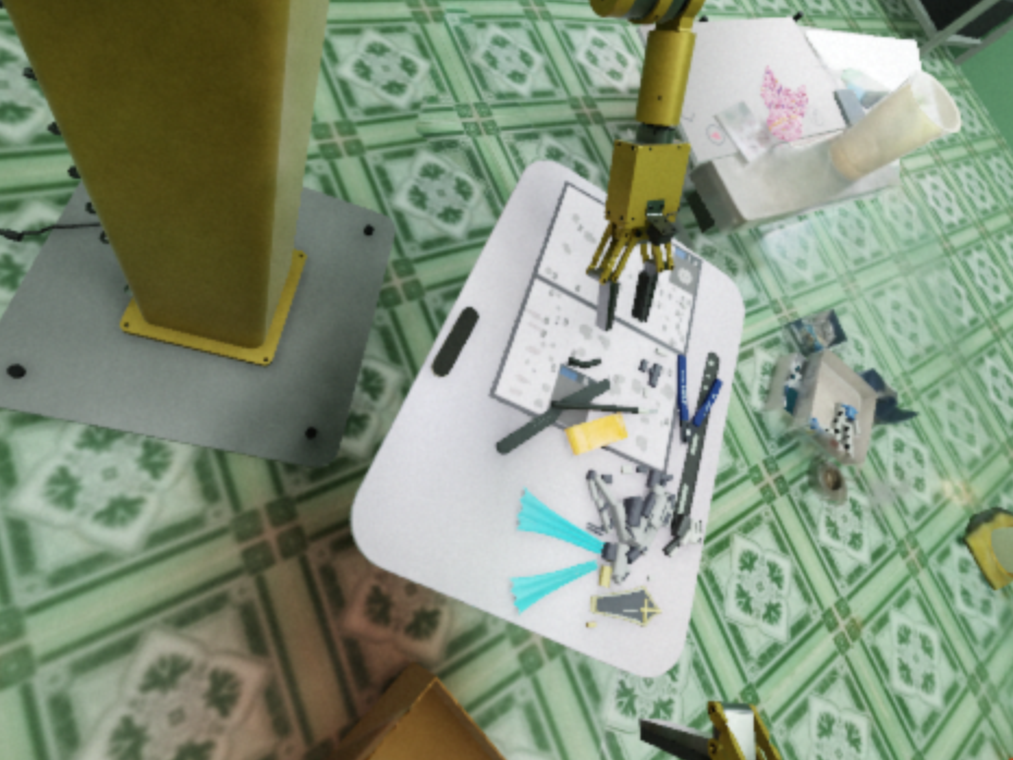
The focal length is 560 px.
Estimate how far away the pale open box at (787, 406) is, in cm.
123.0
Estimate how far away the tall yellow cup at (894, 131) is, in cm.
116.8
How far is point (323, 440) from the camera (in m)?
0.809
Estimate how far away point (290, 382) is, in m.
0.819
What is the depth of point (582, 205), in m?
0.843
